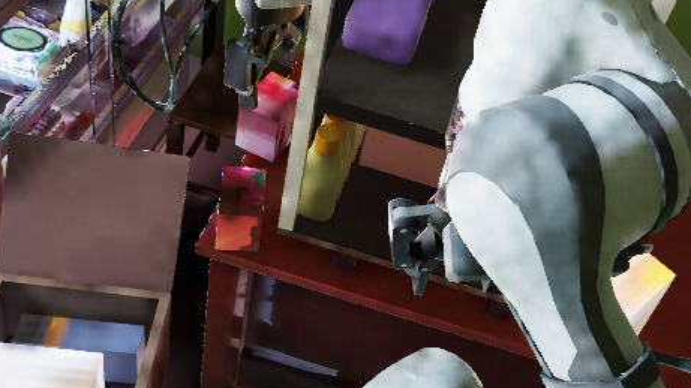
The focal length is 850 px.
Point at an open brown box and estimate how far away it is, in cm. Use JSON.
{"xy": [69, 183], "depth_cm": 117.0}
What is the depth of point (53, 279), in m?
1.189
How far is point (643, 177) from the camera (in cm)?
43.1
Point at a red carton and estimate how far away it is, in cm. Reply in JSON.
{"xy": [240, 226], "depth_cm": 91.2}
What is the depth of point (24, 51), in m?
1.354
